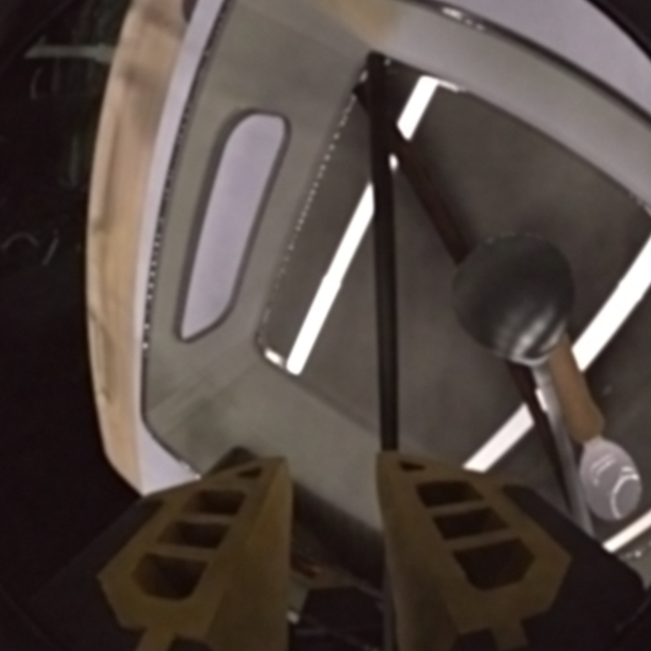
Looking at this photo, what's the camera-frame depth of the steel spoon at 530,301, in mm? Its depth is about 104 millimetres.
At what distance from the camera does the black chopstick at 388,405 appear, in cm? Around 10.5 centimetres.
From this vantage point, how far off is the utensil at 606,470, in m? Maybe 0.126 metres.
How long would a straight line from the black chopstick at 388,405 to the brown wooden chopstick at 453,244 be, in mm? Roughly 58 millimetres in a straight line.
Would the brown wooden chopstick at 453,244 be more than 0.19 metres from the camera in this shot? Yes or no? no
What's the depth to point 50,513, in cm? About 99.0 centimetres.
